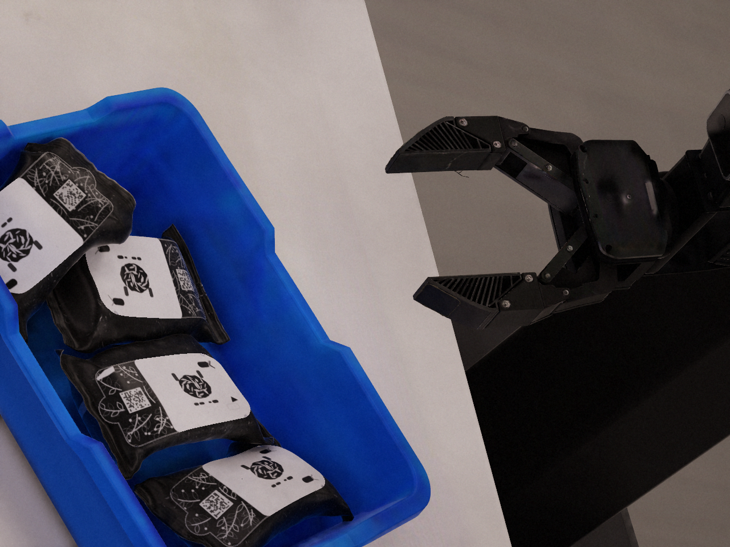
How far does the black packet at column 138, row 406 lie from the point of view of this shot in cm? No need to be exact. Don't use digits. Answer: One hundred thirty-two centimetres.
How far does the point at column 652, row 345 lie from the point of view of this shot in cm? No need to be exact. Don't use digits. Answer: Two hundred two centimetres.
How far does the point at column 23, row 359 lie from the point of view of this shot in cm? No need to be exact. Don't use digits. Answer: One hundred twenty-five centimetres.
How far does the point at column 101, row 29 lie from the point of view of this shot in cm? No need to be exact. Don't use digits. Answer: One hundred fifty-six centimetres.
How far does the point at column 403, row 137 lie from the point of view of this shot in cm? No need to be exact. Don't use digits. Answer: Three hundred seven centimetres.
